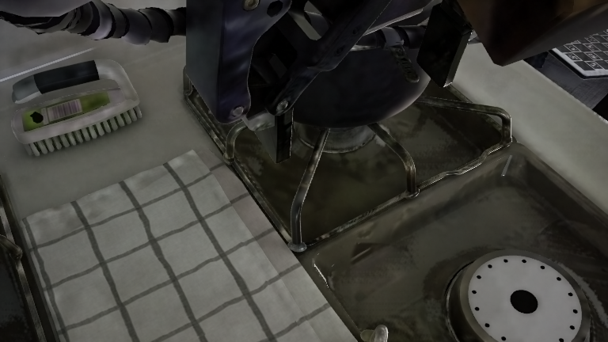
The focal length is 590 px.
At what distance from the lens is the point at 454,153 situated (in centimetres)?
52.2

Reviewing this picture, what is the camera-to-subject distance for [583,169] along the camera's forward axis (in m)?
0.48

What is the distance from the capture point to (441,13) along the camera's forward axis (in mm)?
266

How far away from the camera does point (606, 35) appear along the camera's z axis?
2.710 ft

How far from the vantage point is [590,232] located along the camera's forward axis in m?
0.45

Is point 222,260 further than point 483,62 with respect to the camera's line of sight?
No

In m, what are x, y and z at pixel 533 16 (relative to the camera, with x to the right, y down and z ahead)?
(0.034, -0.023, 0.087)

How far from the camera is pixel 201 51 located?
19.8 centimetres

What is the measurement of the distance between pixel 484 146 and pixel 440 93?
0.07 meters

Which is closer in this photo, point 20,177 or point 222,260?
point 222,260

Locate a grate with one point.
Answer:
(491, 110)

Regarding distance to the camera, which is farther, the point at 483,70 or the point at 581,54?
the point at 581,54

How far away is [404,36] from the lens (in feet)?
0.98

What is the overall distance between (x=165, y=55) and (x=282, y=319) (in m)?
0.31

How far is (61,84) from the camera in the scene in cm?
47.4

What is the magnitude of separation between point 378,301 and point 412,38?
0.680 ft

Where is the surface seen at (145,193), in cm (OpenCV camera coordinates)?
(-12.7, 1.8, 47.1)

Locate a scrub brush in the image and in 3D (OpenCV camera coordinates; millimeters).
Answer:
(71, 120), at (-194, -42, 492)

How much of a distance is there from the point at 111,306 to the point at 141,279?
27 mm
